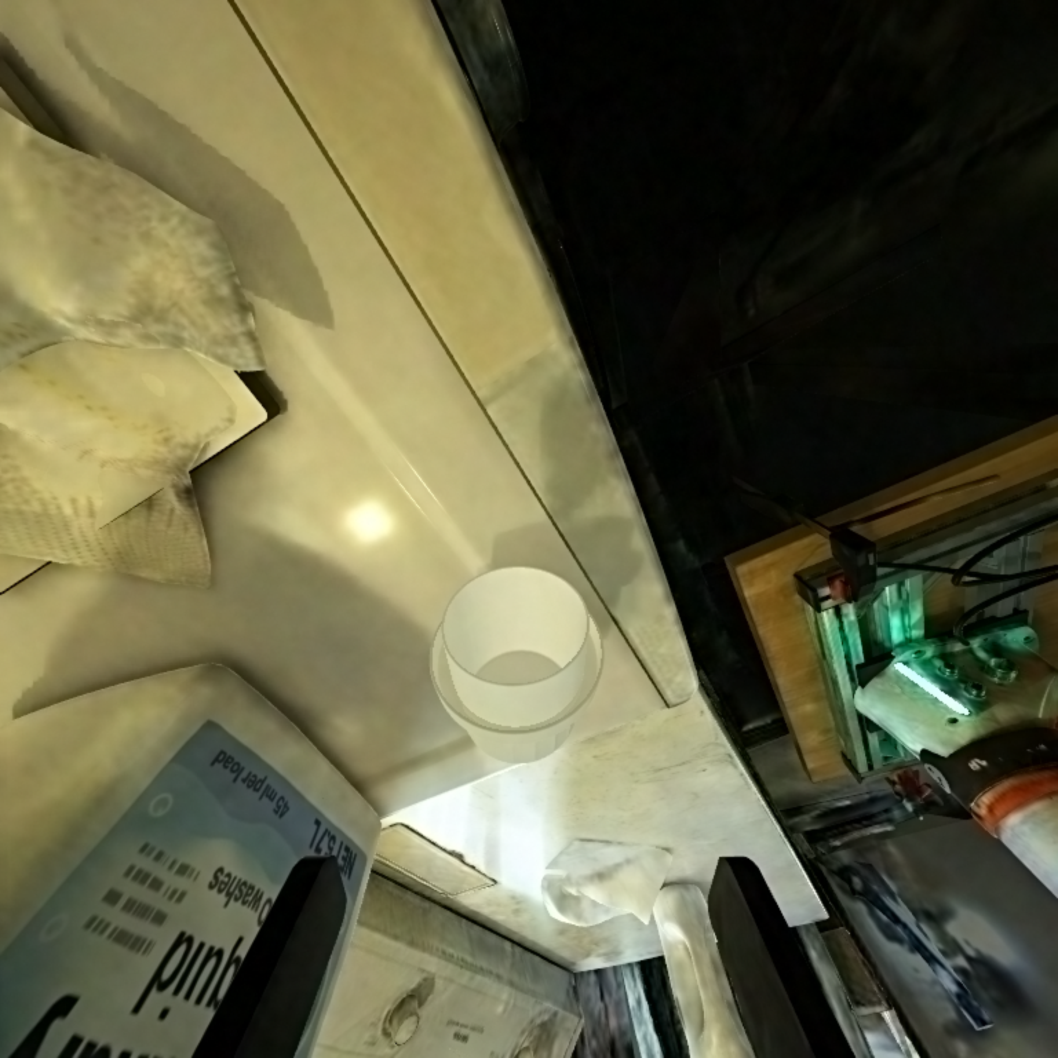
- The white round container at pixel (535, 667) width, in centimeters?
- I'd put it at 6.5 cm.
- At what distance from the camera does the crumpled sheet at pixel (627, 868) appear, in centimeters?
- Looks like 49.1 cm.
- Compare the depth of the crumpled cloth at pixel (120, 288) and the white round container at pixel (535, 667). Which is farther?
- The farther one is the white round container.
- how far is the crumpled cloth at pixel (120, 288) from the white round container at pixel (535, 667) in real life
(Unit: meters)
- Close to 0.201 m.
